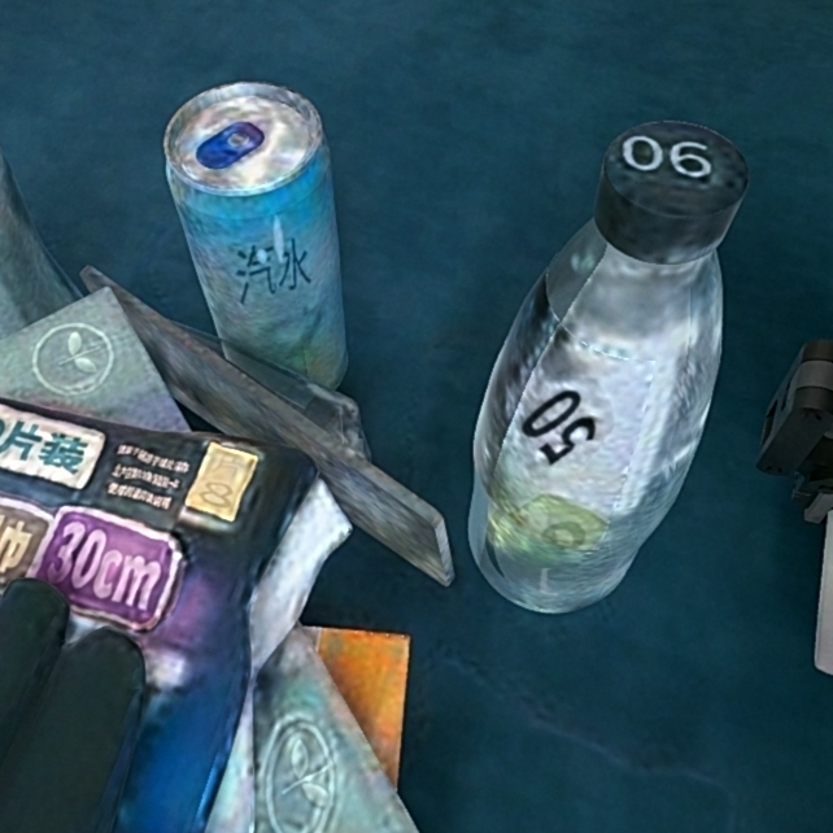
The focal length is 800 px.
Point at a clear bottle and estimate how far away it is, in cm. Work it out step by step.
Location: (554, 454)
Edge pixels: (487, 388), (695, 450)
Span in the image = √((695 - 487)² + (450 - 388)²) = 217 px
Actual span ≈ 6.0 cm
Depth = focal length · actual span / span in the image = 800 · 6.0 / 217 = 22.1 cm
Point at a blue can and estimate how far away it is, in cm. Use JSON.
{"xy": [265, 200], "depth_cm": 26.7}
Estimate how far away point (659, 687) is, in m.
0.315
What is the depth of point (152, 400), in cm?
29.3
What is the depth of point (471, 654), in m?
0.326
